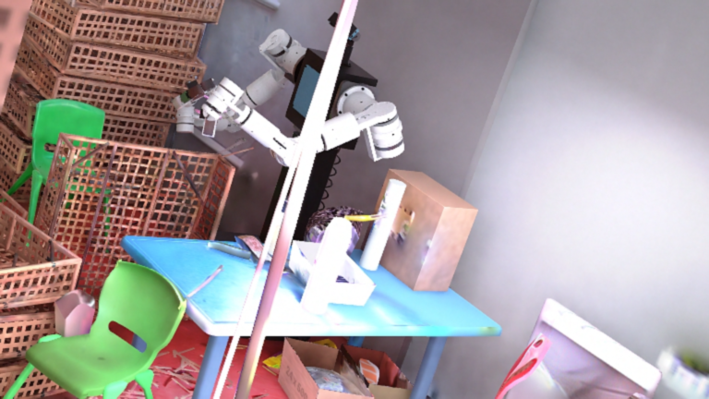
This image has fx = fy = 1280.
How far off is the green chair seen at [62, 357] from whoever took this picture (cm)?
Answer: 373
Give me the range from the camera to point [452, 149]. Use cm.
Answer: 482
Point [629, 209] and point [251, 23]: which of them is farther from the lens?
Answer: point [251, 23]
